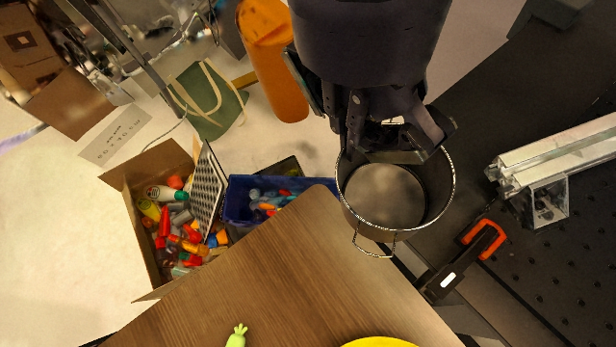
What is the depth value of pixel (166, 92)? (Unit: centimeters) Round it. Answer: Pixel (166, 92) has a depth from the camera of 106cm.
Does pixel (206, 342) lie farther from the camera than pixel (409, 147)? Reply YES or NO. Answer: YES
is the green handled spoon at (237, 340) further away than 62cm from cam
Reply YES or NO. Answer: NO
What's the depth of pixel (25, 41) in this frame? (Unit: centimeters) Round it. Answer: The depth of pixel (25, 41) is 134cm.
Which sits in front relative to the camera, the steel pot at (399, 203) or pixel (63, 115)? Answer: Of pixel (63, 115) and the steel pot at (399, 203), the one nearer the lens is the steel pot at (399, 203).
